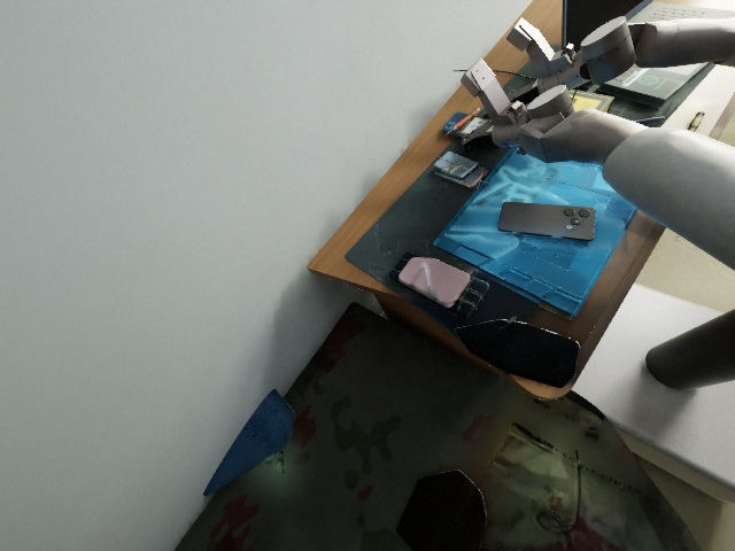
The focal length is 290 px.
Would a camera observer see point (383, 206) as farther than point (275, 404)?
No

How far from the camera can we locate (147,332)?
53.1 cm

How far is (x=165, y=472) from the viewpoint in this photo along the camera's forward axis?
70.5 cm

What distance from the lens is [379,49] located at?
69.3 centimetres

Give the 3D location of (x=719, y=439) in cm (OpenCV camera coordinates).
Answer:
(91.5, 42.5, 76.1)

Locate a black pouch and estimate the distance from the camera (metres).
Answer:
[521,344], 0.487 metres

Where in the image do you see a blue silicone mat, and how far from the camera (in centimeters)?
(549, 262), 55.3 centimeters

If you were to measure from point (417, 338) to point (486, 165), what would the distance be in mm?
524

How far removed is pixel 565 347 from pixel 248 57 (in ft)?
2.282

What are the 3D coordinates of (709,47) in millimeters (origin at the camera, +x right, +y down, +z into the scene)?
(565, -377, 485)

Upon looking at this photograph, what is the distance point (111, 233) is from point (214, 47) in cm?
31.4

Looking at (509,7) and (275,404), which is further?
(509,7)

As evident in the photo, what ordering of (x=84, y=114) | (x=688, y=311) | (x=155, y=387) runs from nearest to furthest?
(x=84, y=114) → (x=155, y=387) → (x=688, y=311)

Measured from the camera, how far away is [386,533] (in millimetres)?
705

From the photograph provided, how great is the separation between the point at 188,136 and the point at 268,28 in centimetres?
22.4

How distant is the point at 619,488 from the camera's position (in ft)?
2.083

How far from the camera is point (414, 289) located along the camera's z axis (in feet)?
1.929

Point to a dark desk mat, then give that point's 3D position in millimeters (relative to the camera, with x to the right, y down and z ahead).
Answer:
[394, 238], at (62, -86, 677)

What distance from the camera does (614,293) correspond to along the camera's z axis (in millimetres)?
501

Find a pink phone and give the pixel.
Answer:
[450,284]

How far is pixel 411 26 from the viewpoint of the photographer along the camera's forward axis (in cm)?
74.7

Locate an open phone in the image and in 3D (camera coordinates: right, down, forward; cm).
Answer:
(457, 117), at (24.4, -42.7, 79.1)
